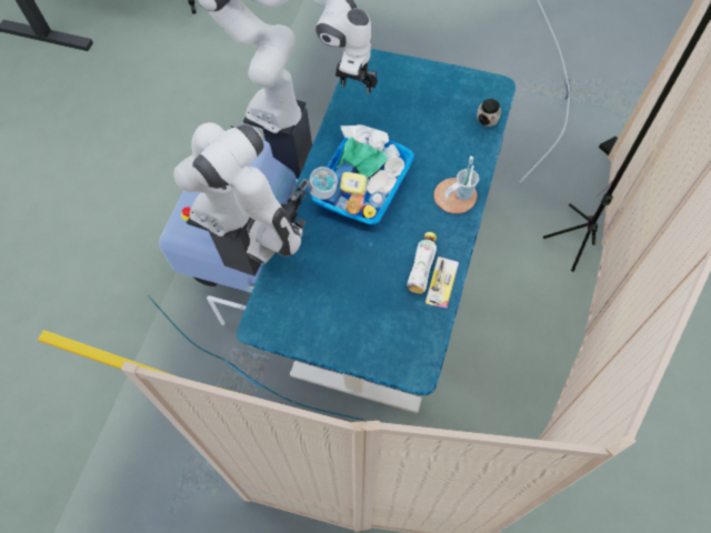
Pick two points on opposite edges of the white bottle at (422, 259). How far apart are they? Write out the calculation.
Actual size ~ 20.6 cm
Edges: (414, 293), (429, 237)
Size in pixels = sqrt((429 - 414)**2 + (293 - 237)**2) = 58 px
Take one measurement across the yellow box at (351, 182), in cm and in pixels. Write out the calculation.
Actual size ~ 10.1 cm
Edges: (341, 181), (367, 185)
Size in pixels = sqrt((367 - 341)**2 + (185 - 181)**2) = 26 px
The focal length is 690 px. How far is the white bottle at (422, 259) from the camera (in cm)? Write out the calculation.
Distance = focal length * actual size / size in pixels = 690 * 20.6 / 58 = 245.1 cm
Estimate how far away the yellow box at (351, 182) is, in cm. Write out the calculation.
Distance = focal length * actual size / size in pixels = 690 * 10.1 / 26 = 268.0 cm
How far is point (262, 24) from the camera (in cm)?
239.4
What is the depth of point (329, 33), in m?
2.199
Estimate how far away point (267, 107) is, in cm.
267.8
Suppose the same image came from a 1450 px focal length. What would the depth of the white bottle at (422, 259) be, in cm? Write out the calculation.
Distance = focal length * actual size / size in pixels = 1450 * 20.6 / 58 = 515.0 cm
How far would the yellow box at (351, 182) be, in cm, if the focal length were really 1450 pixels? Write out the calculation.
Distance = focal length * actual size / size in pixels = 1450 * 10.1 / 26 = 563.3 cm
